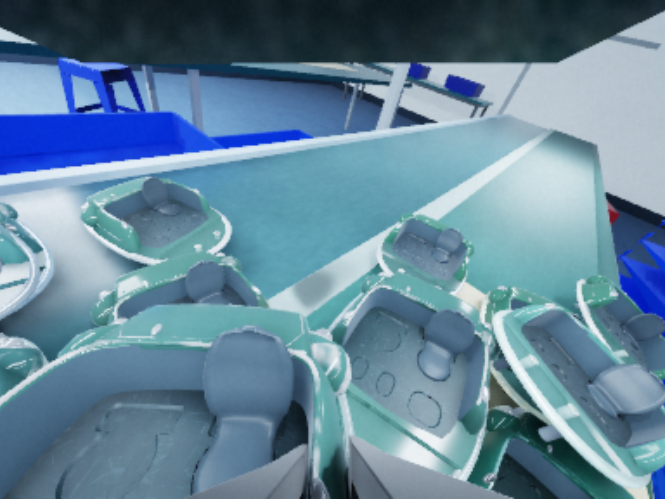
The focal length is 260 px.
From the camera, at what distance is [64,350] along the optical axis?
12.2 centimetres

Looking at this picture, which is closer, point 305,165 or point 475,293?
point 475,293

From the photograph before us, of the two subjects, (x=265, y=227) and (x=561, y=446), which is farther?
(x=265, y=227)

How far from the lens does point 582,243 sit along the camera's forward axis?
72.2 cm

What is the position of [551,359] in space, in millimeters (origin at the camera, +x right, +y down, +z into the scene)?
(205, 103, 247)

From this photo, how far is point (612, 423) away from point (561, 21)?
340 millimetres

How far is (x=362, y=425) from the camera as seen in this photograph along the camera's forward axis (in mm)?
199

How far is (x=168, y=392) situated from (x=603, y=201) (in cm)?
155.7

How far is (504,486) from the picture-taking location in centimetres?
22.0

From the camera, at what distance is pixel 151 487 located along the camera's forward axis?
3.81 inches

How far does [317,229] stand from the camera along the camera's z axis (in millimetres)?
523

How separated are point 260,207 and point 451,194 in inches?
21.55

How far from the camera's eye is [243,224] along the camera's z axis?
48.3cm

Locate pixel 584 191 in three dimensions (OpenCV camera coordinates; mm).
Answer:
(1093, -251, 1143)

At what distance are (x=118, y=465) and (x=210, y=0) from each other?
15.3 centimetres

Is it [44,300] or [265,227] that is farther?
[265,227]

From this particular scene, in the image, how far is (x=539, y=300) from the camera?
370 mm
